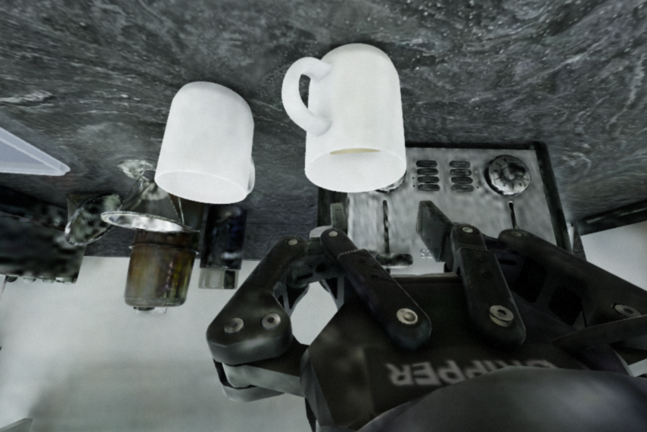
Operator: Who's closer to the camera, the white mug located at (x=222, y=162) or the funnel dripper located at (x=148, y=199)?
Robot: the white mug
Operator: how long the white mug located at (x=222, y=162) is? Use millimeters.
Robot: 115 millimeters
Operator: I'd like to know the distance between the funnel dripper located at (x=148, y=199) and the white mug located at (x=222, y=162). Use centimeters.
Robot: 23.9 centimeters
